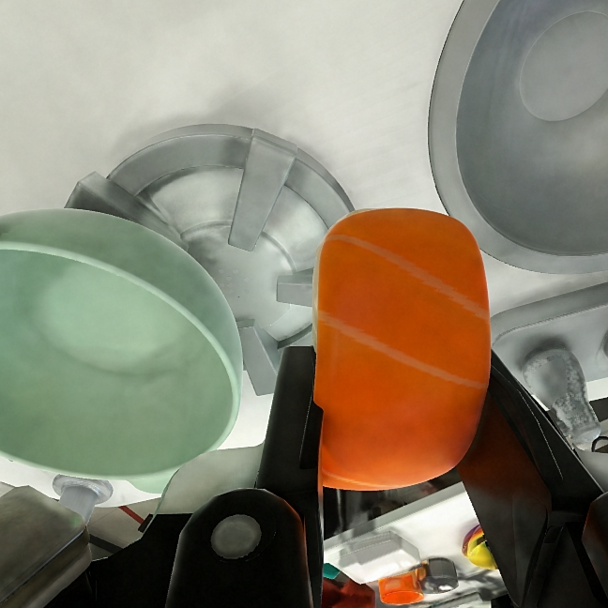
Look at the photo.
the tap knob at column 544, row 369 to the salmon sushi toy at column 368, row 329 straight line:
7.8 inches.
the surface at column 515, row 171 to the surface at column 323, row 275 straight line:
8.5 inches.
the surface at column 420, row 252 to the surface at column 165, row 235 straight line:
5.9 inches.
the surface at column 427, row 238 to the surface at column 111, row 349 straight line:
7.4 inches.
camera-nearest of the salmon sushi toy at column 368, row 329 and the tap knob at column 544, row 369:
The salmon sushi toy.
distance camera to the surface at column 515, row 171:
9.2 inches.
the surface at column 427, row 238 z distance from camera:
2.5 inches.
